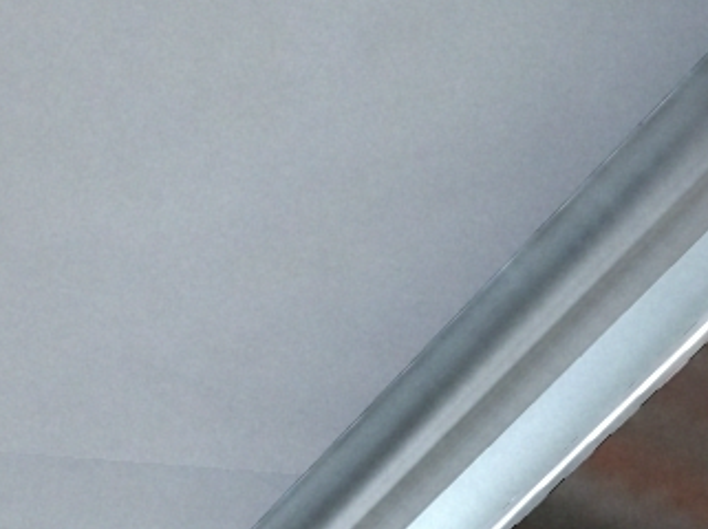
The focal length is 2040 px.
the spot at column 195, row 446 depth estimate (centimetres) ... 28.1
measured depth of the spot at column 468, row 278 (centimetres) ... 27.1
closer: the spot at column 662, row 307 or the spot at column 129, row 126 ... spot at column 129, row 126
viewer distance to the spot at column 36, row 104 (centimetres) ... 23.7
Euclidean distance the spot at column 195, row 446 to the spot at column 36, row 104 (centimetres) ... 6.4
